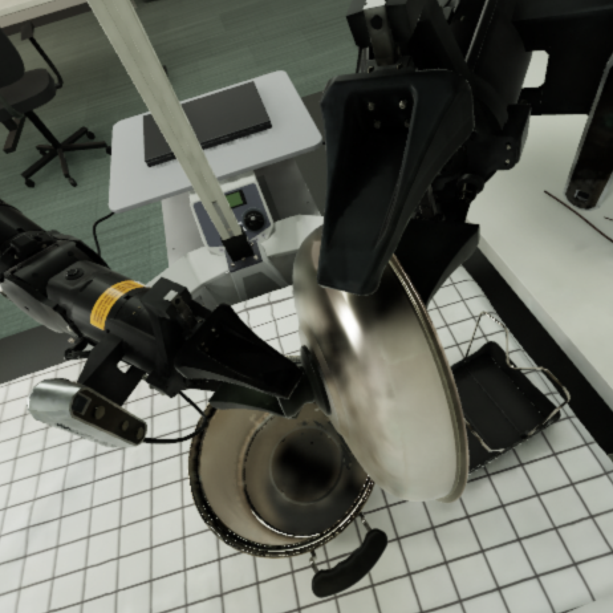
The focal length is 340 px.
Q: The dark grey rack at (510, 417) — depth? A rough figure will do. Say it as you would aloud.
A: forty-five centimetres
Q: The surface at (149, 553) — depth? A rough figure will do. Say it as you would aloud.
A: forty-six centimetres
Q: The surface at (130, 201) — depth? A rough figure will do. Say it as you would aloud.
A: eighty-six centimetres
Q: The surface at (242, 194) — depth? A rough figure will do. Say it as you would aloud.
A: eighty-three centimetres
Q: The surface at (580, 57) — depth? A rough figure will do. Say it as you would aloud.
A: fourteen centimetres
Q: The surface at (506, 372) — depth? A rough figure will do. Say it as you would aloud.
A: forty-nine centimetres
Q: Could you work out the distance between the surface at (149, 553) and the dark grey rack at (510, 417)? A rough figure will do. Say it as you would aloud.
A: fifty-four centimetres
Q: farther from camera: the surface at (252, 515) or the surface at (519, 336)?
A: the surface at (519, 336)
